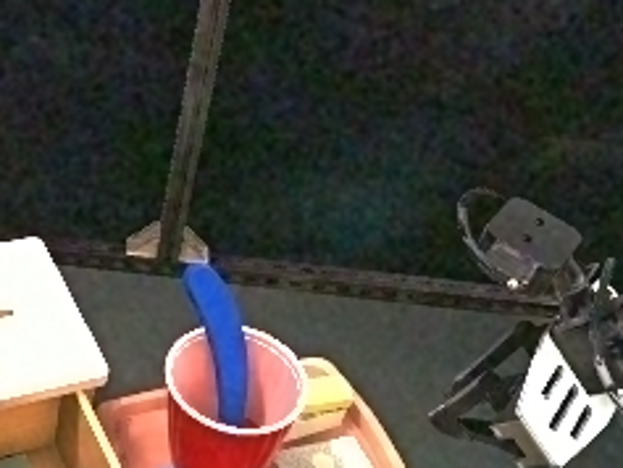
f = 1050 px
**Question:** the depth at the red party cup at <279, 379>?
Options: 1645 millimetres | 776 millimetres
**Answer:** 776 millimetres

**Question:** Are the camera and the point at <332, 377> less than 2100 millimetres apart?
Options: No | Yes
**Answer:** Yes

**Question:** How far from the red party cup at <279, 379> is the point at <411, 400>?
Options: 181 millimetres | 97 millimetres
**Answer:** 181 millimetres

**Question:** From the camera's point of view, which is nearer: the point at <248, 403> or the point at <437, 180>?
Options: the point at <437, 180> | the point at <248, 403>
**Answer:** the point at <248, 403>

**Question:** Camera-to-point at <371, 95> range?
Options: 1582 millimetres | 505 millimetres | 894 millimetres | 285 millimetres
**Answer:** 894 millimetres

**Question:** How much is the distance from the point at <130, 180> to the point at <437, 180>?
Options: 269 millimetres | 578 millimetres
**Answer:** 269 millimetres

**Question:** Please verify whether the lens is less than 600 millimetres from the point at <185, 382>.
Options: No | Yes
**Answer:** No

